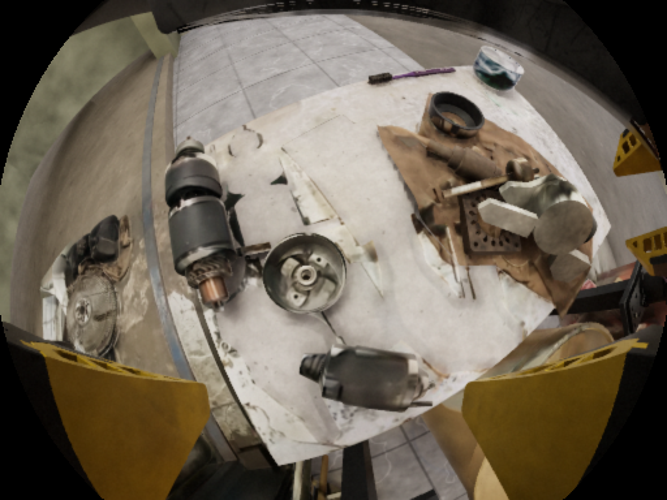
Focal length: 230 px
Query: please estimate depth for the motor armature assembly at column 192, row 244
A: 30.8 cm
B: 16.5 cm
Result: B: 16.5 cm
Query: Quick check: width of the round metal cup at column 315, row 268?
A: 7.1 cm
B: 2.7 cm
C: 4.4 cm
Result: A: 7.1 cm
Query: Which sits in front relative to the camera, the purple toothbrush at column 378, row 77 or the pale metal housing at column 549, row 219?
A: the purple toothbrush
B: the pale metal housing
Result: B: the pale metal housing
